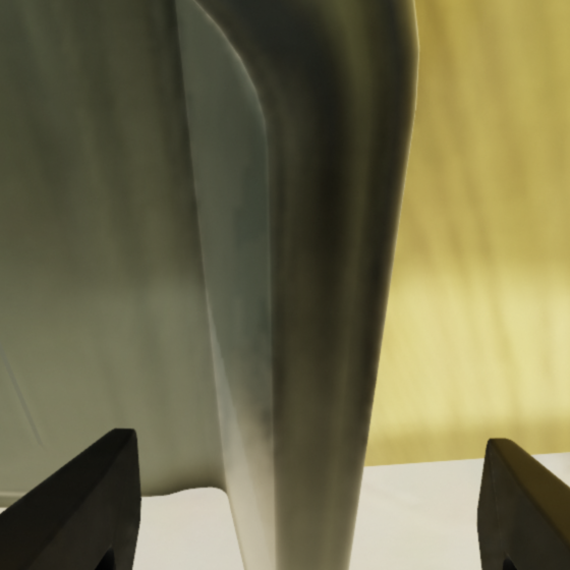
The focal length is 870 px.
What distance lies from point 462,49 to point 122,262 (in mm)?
69

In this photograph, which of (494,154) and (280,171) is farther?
(494,154)

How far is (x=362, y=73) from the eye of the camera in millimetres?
50

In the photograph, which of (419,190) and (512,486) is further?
(419,190)

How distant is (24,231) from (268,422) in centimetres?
7.4

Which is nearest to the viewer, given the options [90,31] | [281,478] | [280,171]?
[280,171]

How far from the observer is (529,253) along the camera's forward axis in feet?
0.49

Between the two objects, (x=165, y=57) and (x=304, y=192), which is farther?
(x=165, y=57)

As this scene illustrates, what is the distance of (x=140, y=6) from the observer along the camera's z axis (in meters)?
0.11

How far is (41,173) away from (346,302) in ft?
0.27

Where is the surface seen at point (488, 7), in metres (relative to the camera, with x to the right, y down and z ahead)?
(0.026, -0.036, 0.111)

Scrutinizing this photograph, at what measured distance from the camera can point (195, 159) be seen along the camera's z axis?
0.399 ft

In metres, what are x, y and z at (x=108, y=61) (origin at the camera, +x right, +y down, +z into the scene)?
(-0.024, -0.031, 0.119)

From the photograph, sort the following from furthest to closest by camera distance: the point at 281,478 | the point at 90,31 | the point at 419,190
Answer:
the point at 419,190, the point at 90,31, the point at 281,478

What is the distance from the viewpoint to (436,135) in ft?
0.42

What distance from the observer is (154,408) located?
190mm

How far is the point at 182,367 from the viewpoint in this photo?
17.9cm

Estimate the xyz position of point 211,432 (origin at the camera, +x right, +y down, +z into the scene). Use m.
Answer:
(-0.016, 0.032, 0.198)

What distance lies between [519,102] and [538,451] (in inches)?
4.16

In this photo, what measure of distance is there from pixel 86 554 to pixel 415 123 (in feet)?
0.24

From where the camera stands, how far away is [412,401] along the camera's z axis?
0.19m

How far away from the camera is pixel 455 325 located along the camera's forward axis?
0.17 meters

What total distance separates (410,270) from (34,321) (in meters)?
0.07
